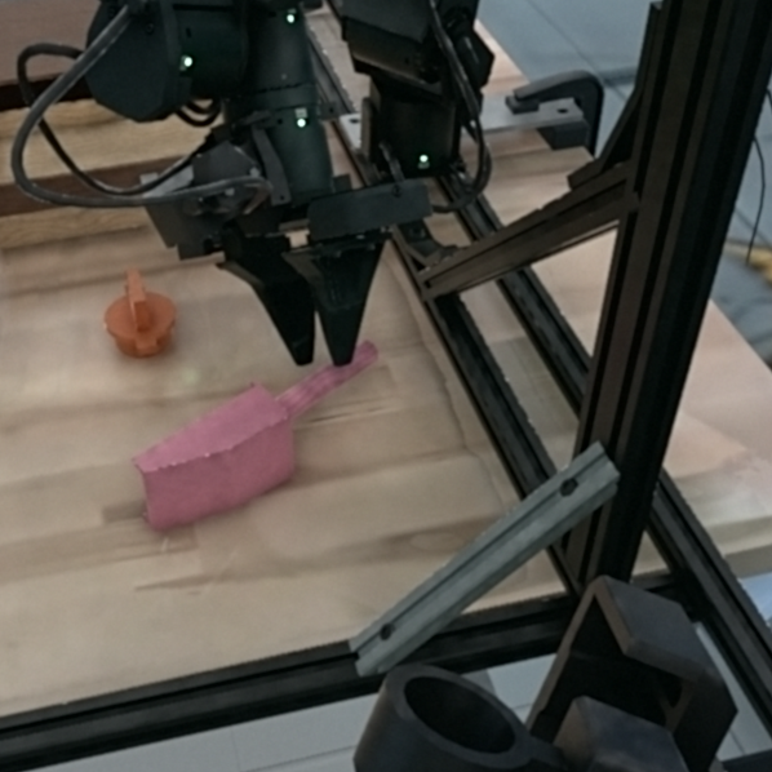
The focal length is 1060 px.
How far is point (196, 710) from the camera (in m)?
0.49
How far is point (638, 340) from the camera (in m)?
0.41
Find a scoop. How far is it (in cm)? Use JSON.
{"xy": [211, 447], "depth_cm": 54.8}
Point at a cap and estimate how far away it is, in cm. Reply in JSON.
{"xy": [137, 323], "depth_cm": 65.4}
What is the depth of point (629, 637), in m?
0.23
